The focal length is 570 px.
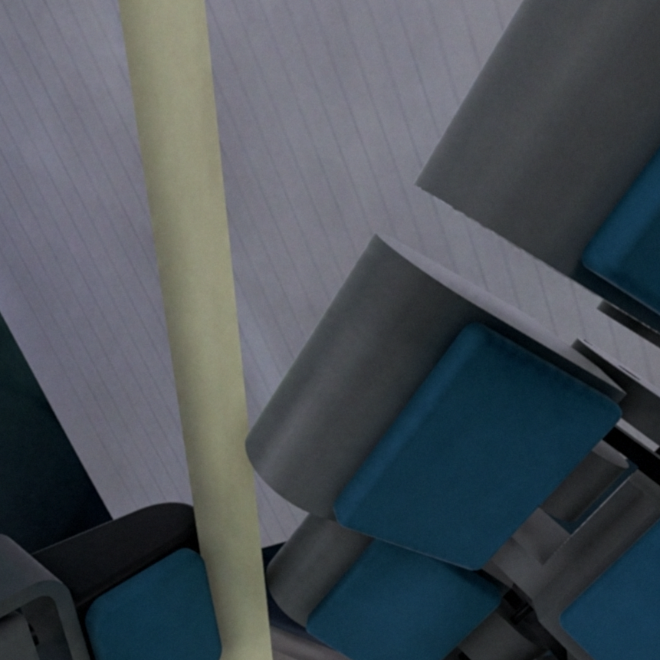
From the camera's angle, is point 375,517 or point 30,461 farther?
point 30,461

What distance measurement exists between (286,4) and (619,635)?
0.645 ft

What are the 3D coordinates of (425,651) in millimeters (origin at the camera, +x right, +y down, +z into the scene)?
(14, 45, 76)

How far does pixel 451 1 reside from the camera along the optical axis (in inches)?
7.34

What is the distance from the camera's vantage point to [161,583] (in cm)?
7.6

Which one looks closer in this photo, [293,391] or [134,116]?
[293,391]

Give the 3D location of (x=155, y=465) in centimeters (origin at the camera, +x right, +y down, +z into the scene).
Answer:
(-7.9, 6.2, 24.9)

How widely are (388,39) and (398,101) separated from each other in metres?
0.018

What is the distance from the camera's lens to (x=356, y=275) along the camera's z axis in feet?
0.166

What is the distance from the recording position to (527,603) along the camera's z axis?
8.2cm

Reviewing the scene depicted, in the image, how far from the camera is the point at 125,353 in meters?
0.238

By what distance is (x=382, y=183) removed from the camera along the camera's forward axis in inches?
8.03

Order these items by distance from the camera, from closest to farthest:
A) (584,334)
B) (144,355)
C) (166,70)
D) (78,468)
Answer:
(166,70) → (584,334) → (144,355) → (78,468)

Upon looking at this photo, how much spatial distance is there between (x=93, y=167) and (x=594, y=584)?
0.711ft

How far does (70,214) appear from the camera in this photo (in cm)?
22.5

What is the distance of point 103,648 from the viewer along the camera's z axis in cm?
7.0

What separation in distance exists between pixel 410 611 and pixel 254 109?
175mm
